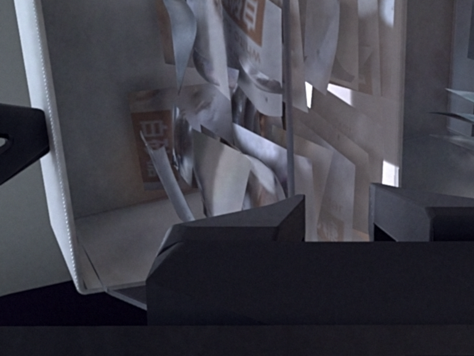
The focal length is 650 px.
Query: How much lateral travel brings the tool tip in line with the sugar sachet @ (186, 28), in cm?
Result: 5.7 cm left
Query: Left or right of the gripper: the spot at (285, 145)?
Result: left
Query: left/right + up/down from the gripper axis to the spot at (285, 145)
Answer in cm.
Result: 1.9 cm left, then 1.4 cm down
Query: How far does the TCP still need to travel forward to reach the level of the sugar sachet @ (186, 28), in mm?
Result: 88 mm
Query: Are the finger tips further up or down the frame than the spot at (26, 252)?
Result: up
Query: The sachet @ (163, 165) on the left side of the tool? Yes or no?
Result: yes
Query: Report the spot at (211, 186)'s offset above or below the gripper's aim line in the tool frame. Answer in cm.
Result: 2.5 cm down
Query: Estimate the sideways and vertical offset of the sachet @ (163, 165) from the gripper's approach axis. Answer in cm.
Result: 6.6 cm left, then 1.6 cm down
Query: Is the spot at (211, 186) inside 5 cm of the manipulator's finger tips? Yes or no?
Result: no
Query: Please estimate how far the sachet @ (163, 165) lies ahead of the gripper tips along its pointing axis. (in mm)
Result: 71 mm
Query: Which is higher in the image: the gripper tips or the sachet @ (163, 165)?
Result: the sachet @ (163, 165)
